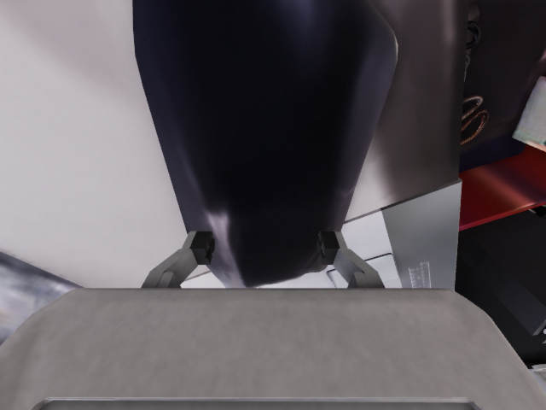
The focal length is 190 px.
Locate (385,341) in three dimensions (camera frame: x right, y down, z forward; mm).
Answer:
(44, 53, 75)

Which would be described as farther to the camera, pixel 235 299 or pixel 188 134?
pixel 188 134

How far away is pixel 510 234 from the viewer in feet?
1.51

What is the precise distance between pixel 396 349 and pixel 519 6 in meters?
0.59

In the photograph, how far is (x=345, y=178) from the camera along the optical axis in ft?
0.50

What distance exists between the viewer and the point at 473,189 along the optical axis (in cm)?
47.1

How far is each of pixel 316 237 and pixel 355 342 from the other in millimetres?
117

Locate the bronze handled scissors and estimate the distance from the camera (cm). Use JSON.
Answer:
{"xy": [480, 126], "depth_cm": 41.7}

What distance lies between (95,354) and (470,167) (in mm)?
735

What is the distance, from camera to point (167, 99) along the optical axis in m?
0.10

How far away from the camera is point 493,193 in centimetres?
44.3

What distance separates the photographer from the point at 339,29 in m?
0.09

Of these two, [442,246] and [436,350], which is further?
[442,246]

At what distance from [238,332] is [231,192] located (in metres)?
0.09

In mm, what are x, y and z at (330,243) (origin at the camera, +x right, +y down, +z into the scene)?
(37, 25, 125)

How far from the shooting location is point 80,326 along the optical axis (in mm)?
79

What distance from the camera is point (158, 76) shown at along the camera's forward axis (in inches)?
3.87

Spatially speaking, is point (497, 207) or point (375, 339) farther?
point (497, 207)
